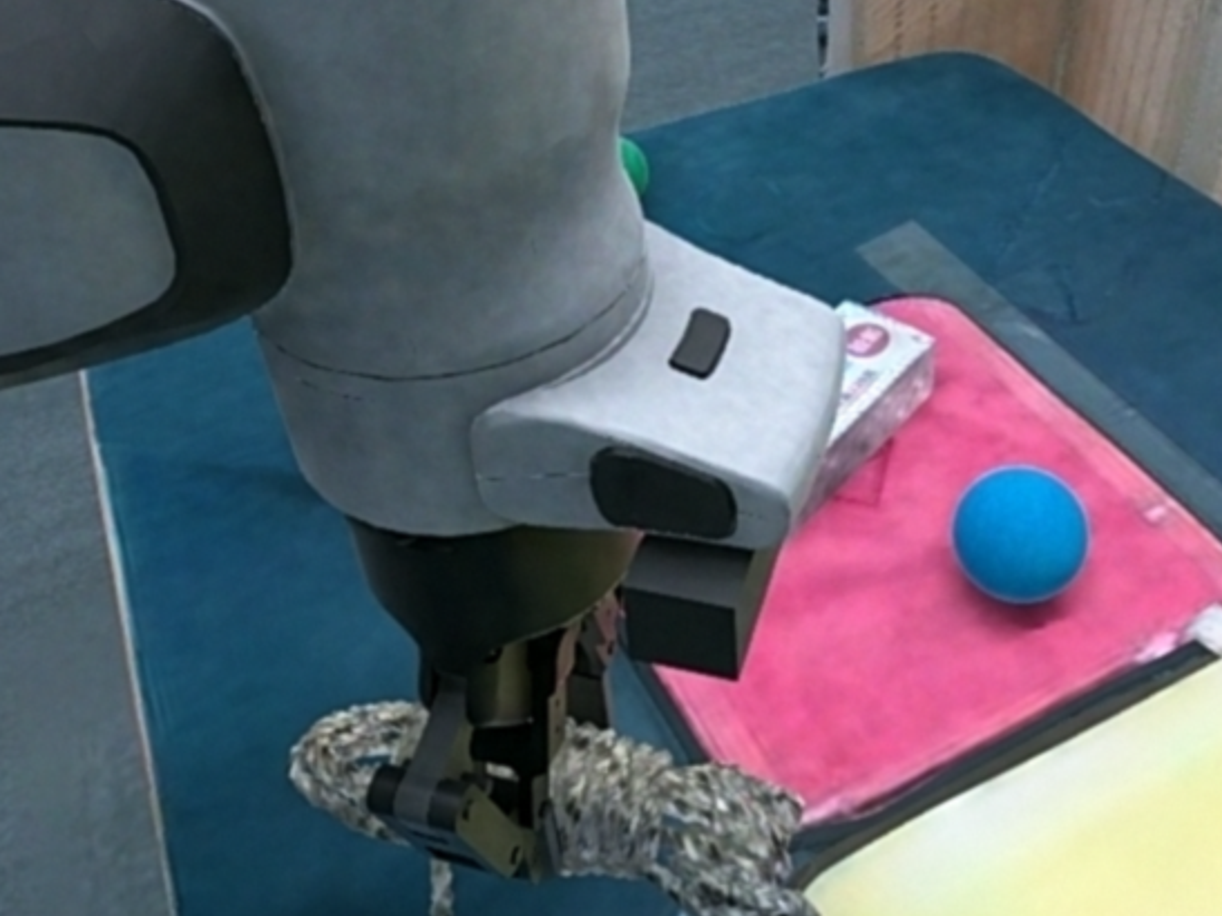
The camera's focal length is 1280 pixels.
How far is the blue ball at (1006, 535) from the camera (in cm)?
56.6
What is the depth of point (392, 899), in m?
0.492
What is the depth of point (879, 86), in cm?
102.1
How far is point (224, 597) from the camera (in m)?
0.611
